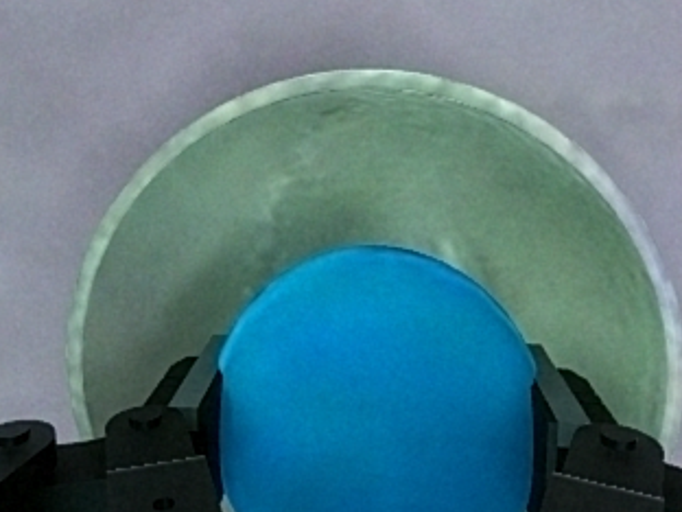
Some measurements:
relative depth the spot at pixel [20, 22] wrt the blue ball @ [368, 399] (metres):
0.063
relative depth the spot at pixel [243, 178] wrt the spot at pixel [149, 480] (metres):
0.074
relative depth the spot at pixel [9, 353] wrt the spot at pixel [99, 7] (metres):
0.027
the spot at pixel [610, 370] observed depth (metres):
0.156
the spot at pixel [5, 38] camera distance (metres):
0.178
